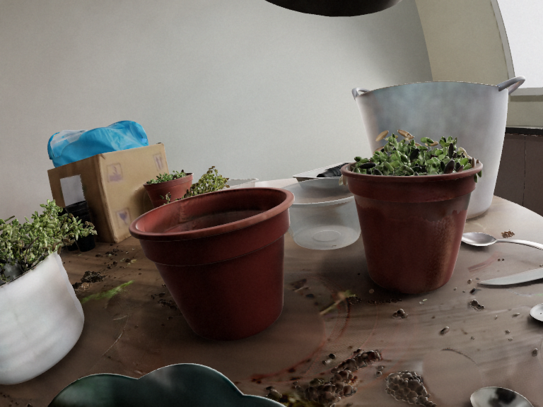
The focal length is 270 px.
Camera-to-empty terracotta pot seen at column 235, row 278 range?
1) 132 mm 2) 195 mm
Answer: 2)
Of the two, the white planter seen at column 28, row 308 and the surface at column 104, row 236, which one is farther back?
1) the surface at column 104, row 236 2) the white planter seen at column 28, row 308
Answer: 1)
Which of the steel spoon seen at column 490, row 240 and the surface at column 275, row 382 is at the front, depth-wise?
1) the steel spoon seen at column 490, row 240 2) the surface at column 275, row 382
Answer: 2)
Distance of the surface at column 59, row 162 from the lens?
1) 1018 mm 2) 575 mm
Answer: 2)
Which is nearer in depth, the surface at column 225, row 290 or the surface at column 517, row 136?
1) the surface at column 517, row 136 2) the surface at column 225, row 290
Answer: 2)
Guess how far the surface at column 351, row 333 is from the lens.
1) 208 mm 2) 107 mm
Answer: 1)
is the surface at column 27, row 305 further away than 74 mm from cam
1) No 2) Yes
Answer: 2)
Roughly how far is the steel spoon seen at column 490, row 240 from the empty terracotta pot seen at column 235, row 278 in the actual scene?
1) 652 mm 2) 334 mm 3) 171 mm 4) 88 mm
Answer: 2)
